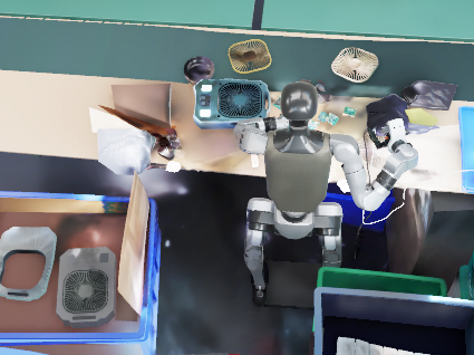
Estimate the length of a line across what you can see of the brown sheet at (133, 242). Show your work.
True size ≈ 49.3 cm
Edge pixels: (127, 321), (139, 178)
Apparent size = √((139 − 127)² + (321 − 178)²) = 144 px
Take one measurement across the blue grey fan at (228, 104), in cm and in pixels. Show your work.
True size ≈ 27.5 cm
Edge pixels: (195, 104), (270, 104)
Apparent size = 270 − 195 = 75 px
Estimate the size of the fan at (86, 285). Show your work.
True size ≈ 28.8 cm
Edge pixels: (85, 327), (87, 247)
Apparent size = √((87 − 85)² + (327 − 247)²) = 80 px
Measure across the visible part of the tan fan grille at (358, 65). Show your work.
True size ≈ 15.2 cm
Edge pixels: (338, 55), (372, 72)
Apparent size = √((372 − 338)² + (72 − 55)²) = 38 px
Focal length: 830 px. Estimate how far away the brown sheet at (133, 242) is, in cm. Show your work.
Depth = focal length × true size / apparent size = 830 × 49.3 / 144 = 284.2 cm
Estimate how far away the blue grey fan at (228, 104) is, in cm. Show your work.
Depth = focal length × true size / apparent size = 830 × 27.5 / 75 = 304.3 cm
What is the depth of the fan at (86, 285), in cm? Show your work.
Depth = focal length × true size / apparent size = 830 × 28.8 / 80 = 298.8 cm
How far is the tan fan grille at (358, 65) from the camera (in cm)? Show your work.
Depth = focal length × true size / apparent size = 830 × 15.2 / 38 = 332.0 cm
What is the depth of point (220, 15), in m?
3.39
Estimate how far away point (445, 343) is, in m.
2.65
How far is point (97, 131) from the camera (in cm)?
305.1
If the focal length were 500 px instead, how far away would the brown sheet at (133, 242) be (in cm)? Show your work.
Depth = focal length × true size / apparent size = 500 × 49.3 / 144 = 171.2 cm
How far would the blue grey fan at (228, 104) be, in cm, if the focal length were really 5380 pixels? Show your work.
Depth = focal length × true size / apparent size = 5380 × 27.5 / 75 = 1972.7 cm
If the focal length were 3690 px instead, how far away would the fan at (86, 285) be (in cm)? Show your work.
Depth = focal length × true size / apparent size = 3690 × 28.8 / 80 = 1328.4 cm
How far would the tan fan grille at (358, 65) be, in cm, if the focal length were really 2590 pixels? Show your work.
Depth = focal length × true size / apparent size = 2590 × 15.2 / 38 = 1036.0 cm
